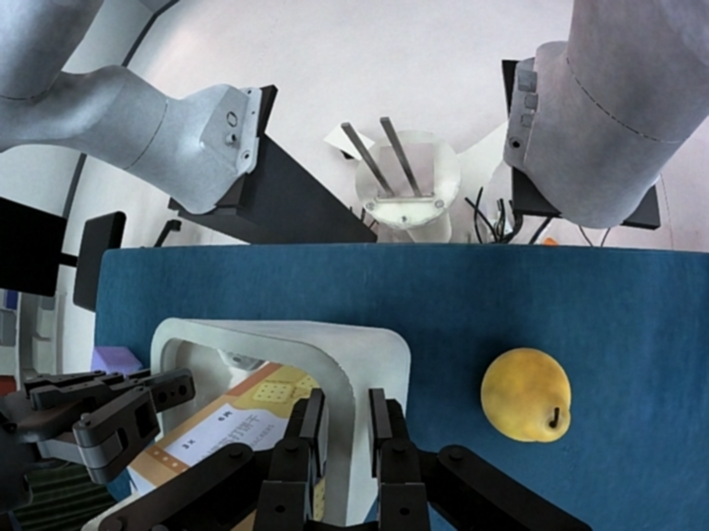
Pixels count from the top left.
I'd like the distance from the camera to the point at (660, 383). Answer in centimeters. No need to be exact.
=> Somewhere near 19 centimeters.
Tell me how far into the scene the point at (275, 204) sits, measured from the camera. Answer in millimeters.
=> That's 492 millimeters.
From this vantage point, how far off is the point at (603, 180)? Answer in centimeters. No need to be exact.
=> Depth: 18 centimeters.
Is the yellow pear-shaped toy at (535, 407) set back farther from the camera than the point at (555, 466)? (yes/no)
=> No.
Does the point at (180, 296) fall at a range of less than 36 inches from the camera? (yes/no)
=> Yes.
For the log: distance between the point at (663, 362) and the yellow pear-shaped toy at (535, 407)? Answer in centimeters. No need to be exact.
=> My estimate is 20 centimeters.
